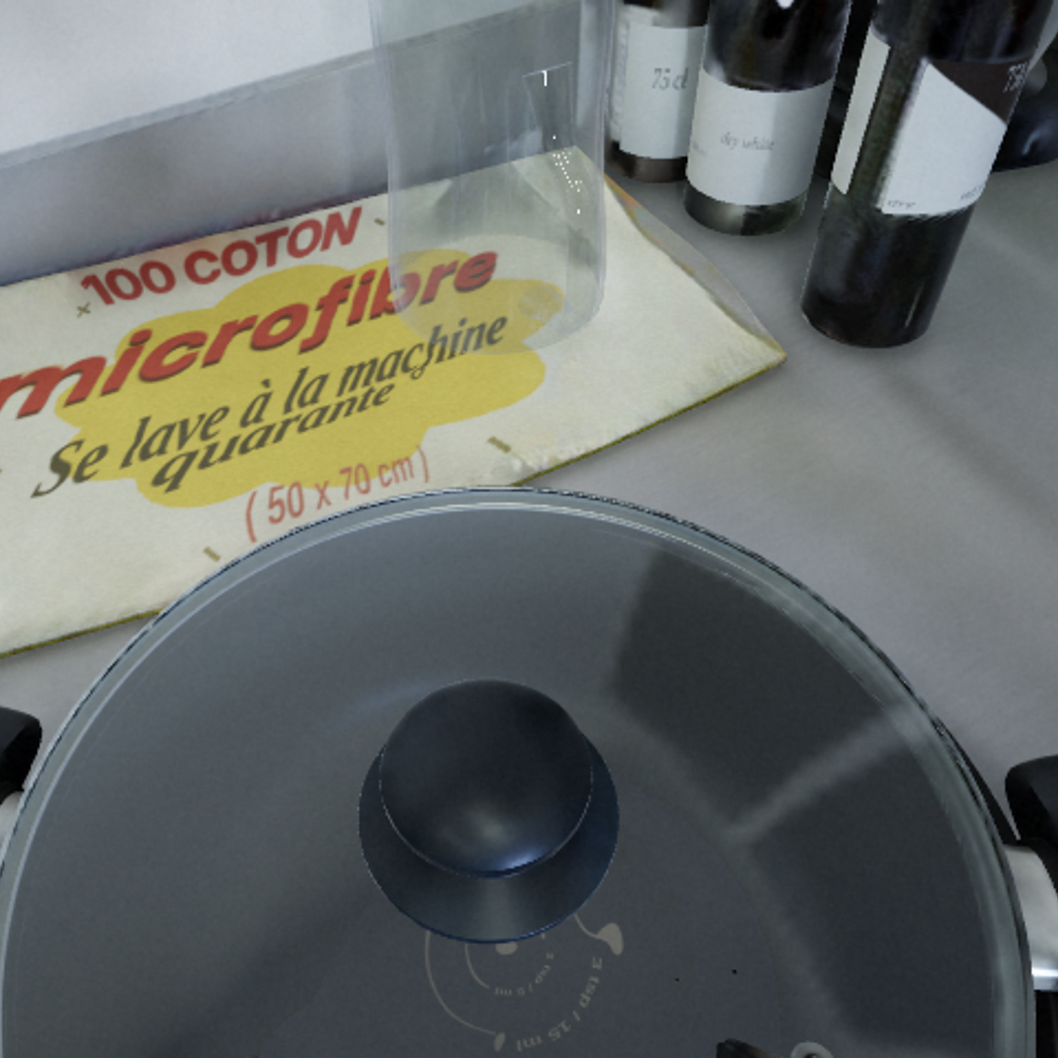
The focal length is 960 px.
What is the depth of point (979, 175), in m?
0.47
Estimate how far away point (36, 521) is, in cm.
47.5
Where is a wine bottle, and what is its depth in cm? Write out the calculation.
Location: (911, 82)
Endpoints: (842, 132), (984, 185)
Apparent size = sqrt((984 - 842)^2 + (185 - 132)^2) = 152 px
Physical size: about 7.4 cm
Depth = focal length * physical size / apparent size = 960 * 7.4 / 152 = 46.7 cm
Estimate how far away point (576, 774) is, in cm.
20.3
